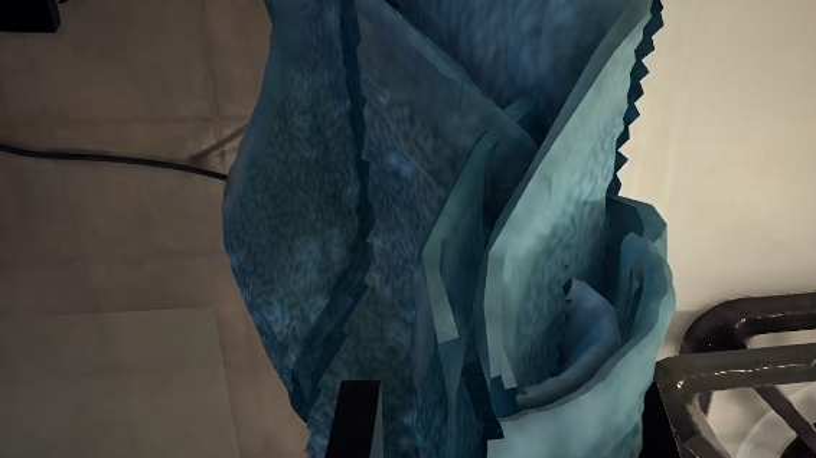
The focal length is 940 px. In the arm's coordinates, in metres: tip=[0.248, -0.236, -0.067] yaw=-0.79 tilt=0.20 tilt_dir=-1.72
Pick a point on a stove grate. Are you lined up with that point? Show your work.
Stove grate: pixel (710, 336)
Where the gripper would land: (493, 410)
Offset right in the picture ≈ 0.114 m
Offset up in the picture ≈ -0.125 m (as if seen from straight overhead; perspective puts the point's pixel above the landing spot)
Picture right, in the arm's axes = (cos(yaw), sin(yaw)) = (cos(-0.79), sin(-0.79)) = (0.704, -0.710)
Picture up, in the arm's axes = (-sin(yaw), cos(yaw)) = (0.710, 0.704)
Move = offset right × picture right + offset up × picture up = 0.114 × (0.704, -0.710) + (-0.125) × (0.710, 0.704) = (-0.008, -0.169) m
Target = tip + move = (0.248, -0.236) + (-0.008, -0.169) = (0.240, -0.405) m
Length of the move = √((-0.008)² + (-0.169)²) = 0.169 m
Lined up (within 0.02 m)? 0.169 ≥ 0.02, so no
